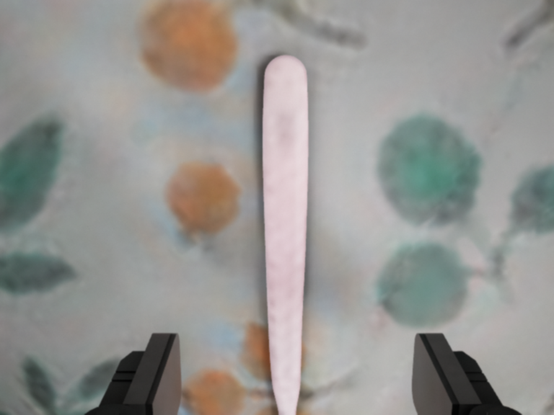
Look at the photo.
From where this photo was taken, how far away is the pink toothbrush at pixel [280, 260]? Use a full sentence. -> The distance between the camera and the pink toothbrush at pixel [280, 260] comes out to 20 centimeters.
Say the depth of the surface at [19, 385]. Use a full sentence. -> From where the picture was taken, the surface at [19, 385] is about 22 centimeters away.
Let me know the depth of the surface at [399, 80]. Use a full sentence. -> The surface at [399, 80] appears at a camera distance of 19 centimeters.
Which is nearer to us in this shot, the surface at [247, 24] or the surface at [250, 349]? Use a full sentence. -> Of the surface at [247, 24] and the surface at [250, 349], the one in front from the camera's view is the surface at [247, 24].
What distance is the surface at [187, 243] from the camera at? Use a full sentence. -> The distance between the lens and the surface at [187, 243] is 21 centimeters.
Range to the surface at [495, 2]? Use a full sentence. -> In this image, the depth of the surface at [495, 2] is roughly 19 centimeters.
